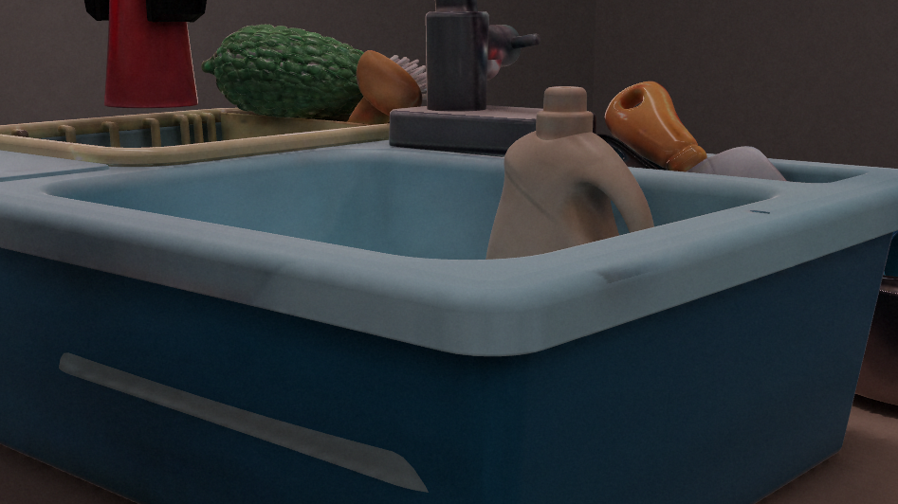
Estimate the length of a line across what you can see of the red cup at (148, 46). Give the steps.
Actual size ≈ 3.7 cm
Edges: (107, 46), (190, 46)
Size in pixels = 190 − 107 = 83 px
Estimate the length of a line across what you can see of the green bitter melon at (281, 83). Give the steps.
Actual size ≈ 4.5 cm
Edges: (280, 117), (284, 26)
Size in pixels = √((284 − 280)² + (117 − 26)²) = 91 px
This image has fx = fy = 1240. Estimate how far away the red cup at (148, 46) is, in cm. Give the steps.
Distance from the camera = focal length × actual size ÷ size in pixels = 1240 × 3.7 ÷ 83 = 55.3 cm
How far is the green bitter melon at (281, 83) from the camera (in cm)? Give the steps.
Distance from the camera = focal length × actual size ÷ size in pixels = 1240 × 4.5 ÷ 91 = 61.3 cm
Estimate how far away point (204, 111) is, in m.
0.659
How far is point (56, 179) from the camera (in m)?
0.445
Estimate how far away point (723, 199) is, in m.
0.431
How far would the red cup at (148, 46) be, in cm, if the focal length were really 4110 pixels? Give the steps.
Distance from the camera = focal length × actual size ÷ size in pixels = 4110 × 3.7 ÷ 83 = 183.2 cm
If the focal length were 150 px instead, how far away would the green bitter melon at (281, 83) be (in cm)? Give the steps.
Distance from the camera = focal length × actual size ÷ size in pixels = 150 × 4.5 ÷ 91 = 7.4 cm
